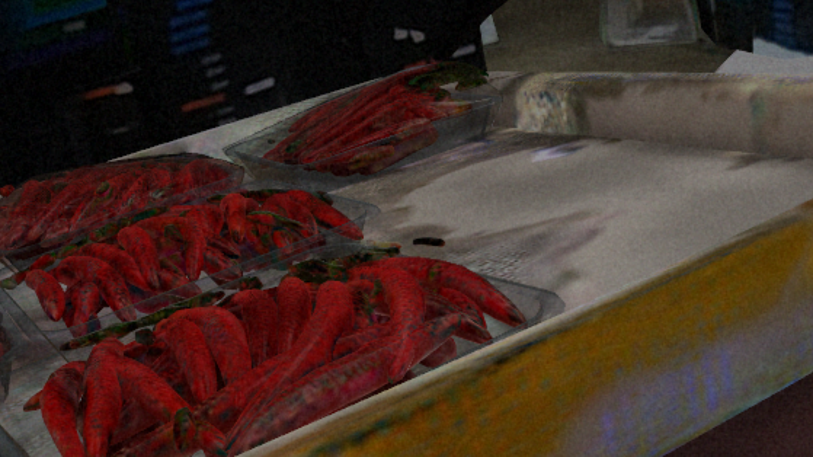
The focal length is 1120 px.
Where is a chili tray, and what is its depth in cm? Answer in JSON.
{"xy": [397, 104], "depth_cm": 54.9}
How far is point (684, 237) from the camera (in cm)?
34.9
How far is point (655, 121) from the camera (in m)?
0.47
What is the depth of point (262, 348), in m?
0.28
